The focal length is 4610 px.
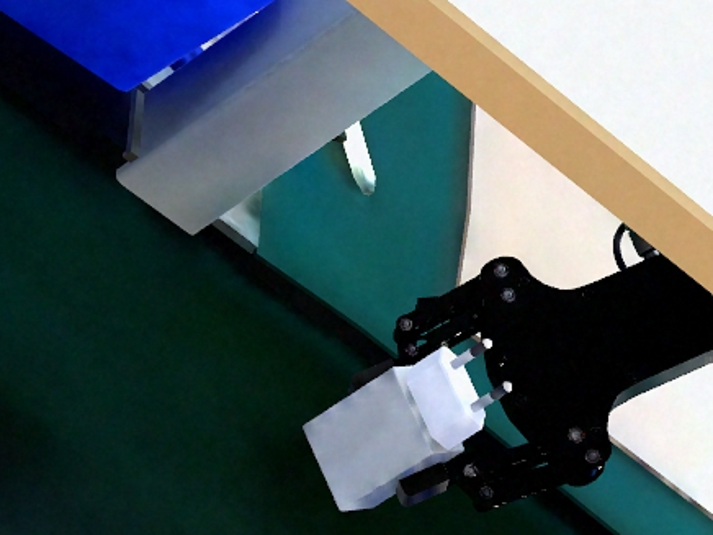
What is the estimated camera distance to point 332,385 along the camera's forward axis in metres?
1.833

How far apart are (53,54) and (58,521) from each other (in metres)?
0.216

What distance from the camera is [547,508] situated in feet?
6.260

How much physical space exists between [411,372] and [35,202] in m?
0.156

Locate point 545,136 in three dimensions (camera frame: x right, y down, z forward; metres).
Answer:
(0.044, -0.031, 1.086)

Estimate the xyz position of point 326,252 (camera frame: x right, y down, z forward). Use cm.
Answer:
(-1.2, -0.6, 185.6)

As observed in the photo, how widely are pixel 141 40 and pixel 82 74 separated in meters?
0.031

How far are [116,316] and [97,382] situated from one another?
0.039m

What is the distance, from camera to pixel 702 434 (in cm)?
200.5

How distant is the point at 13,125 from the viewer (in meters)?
1.758

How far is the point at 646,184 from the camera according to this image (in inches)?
43.11

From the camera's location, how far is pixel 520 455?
1.741 m

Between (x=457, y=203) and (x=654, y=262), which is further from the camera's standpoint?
(x=457, y=203)

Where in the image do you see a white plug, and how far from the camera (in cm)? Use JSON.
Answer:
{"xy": [411, 406], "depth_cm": 172.6}

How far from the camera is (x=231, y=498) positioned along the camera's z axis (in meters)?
1.742

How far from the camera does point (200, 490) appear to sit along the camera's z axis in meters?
1.730
